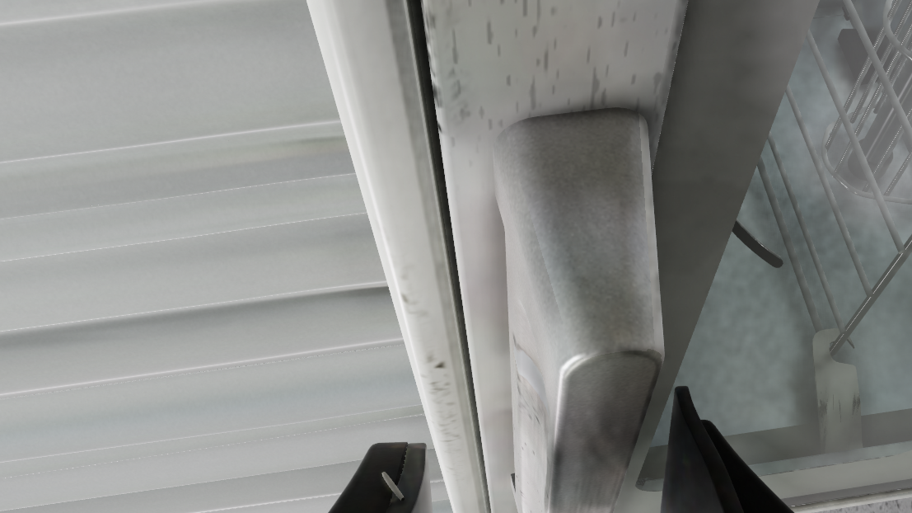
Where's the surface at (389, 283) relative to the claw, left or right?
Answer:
The surface at (389, 283)? left.
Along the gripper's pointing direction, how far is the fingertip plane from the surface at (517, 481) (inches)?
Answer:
Looks like 1.7 in.
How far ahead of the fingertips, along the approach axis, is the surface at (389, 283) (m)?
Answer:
0.013 m.
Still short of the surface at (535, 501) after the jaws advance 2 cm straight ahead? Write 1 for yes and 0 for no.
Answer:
1
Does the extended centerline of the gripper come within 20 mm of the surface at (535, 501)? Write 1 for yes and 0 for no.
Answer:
0
